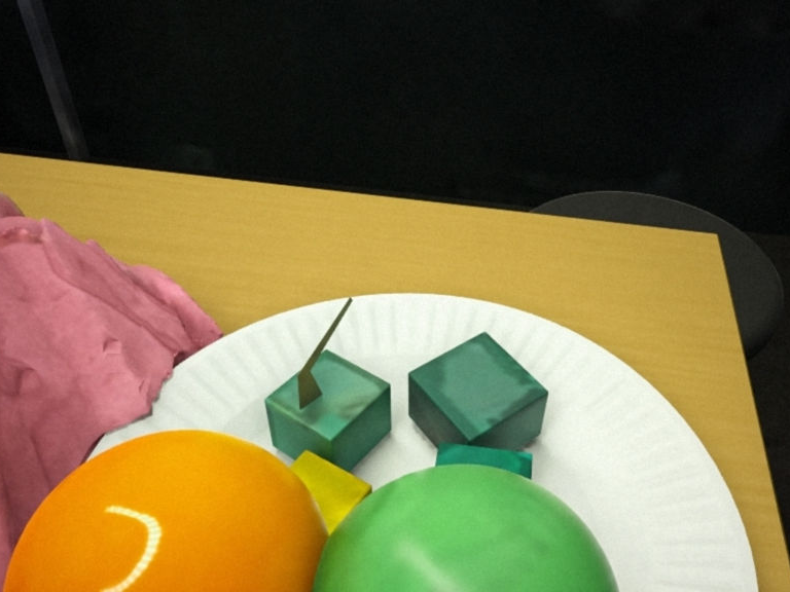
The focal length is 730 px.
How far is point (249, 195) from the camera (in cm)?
43.0
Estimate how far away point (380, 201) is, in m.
0.43
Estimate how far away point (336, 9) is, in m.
1.97
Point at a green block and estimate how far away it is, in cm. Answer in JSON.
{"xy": [447, 409], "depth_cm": 26.4}
